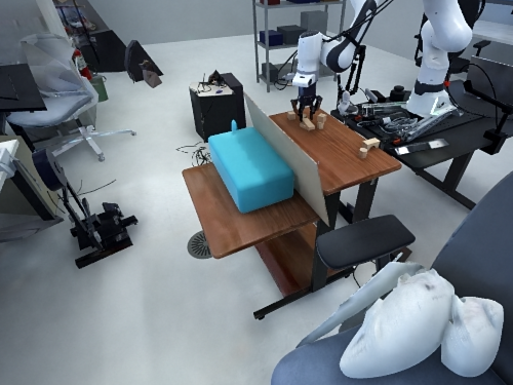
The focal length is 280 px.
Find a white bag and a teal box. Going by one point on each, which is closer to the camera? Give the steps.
White bag: pixel (471, 335), depth ≈ 57.7 cm
Teal box: pixel (253, 156), depth ≈ 108.8 cm
Comparison: 57.7 < 108.8
Answer: white bag
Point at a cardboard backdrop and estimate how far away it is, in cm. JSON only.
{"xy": [308, 178], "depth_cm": 90.4}
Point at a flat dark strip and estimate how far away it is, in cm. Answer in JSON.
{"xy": [402, 150], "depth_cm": 116.2}
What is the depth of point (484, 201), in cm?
63.7
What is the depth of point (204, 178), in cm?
120.7
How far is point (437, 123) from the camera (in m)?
1.336
